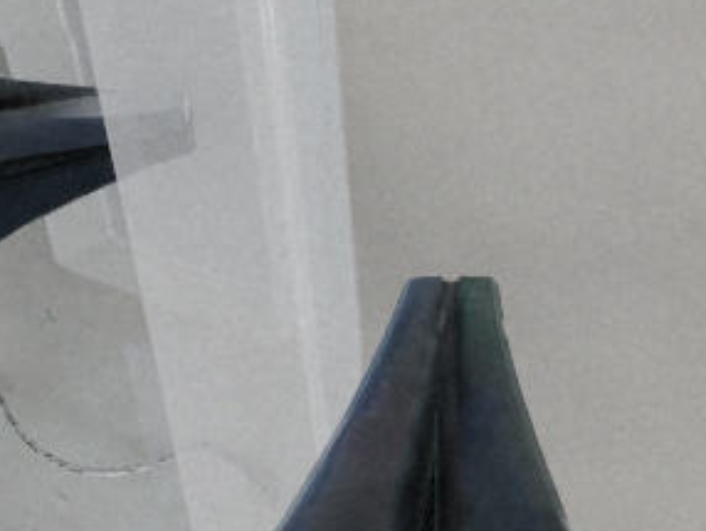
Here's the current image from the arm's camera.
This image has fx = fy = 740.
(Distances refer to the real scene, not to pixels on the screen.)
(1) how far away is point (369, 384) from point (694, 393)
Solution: 0.095 m
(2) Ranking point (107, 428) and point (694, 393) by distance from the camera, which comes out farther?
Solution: point (107, 428)
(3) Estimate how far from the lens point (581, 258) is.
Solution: 0.147 m
